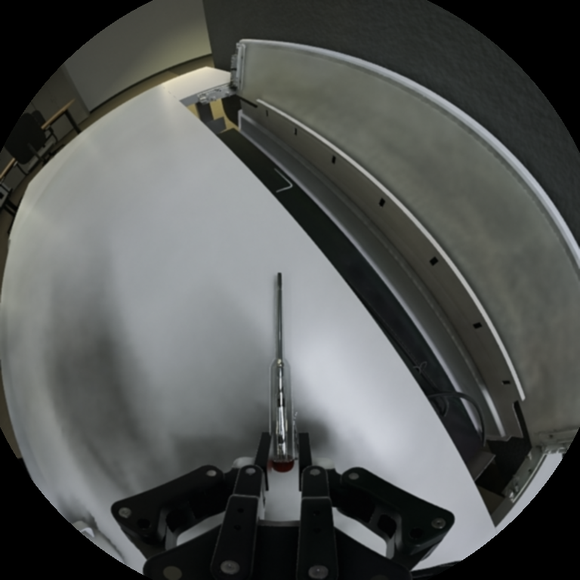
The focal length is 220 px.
Find the distance between point (201, 257) and the camera. Reply in plain English. I'd say 180 millimetres.
Determine whether point (384, 98) is positioned at a distance of less than 400 millimetres from the camera. Yes.
between point (326, 211) and point (381, 402) which is further from camera
Reply in plain English. I think point (326, 211).
I'd like to know which is nearer the camera: point (202, 350) or point (234, 242). Reply in plain English. Point (202, 350) sits closer.
What's the distance to point (349, 352) from the camera position? Reply in plain English. Somewhere near 153 millimetres.
